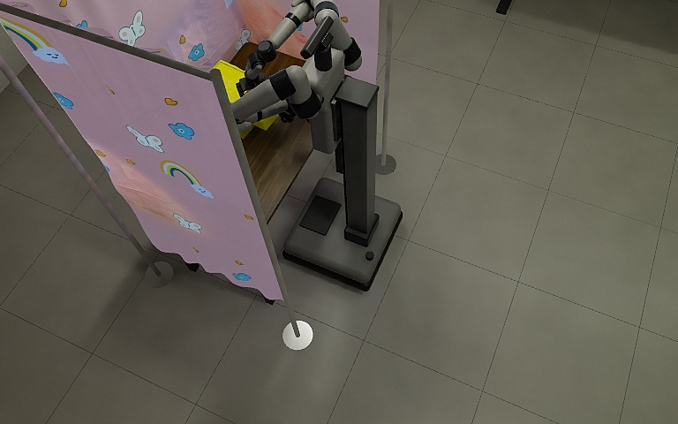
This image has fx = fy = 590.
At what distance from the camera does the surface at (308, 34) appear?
about 8.8 feet
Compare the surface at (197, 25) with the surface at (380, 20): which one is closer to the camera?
the surface at (197, 25)
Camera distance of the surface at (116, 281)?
about 10.1 feet
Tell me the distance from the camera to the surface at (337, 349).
about 9.4 feet
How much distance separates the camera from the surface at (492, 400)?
about 8.9 feet
